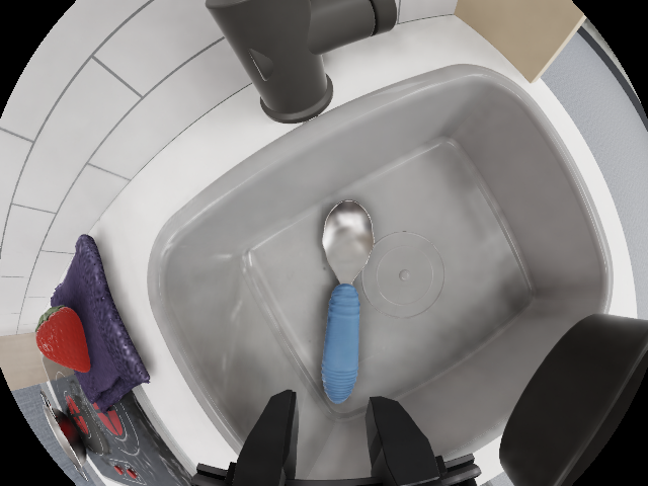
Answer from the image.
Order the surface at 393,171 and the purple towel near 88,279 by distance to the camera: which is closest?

The purple towel near 88,279.

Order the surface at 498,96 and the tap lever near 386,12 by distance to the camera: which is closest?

The tap lever near 386,12.

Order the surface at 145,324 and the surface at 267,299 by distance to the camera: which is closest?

The surface at 145,324.

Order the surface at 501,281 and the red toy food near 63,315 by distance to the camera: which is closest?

The red toy food near 63,315.

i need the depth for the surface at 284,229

16.3 cm.

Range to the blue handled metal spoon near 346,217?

15.4 cm.

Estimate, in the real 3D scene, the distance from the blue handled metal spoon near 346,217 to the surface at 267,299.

7.8 cm.

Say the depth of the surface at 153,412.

9.7 cm.

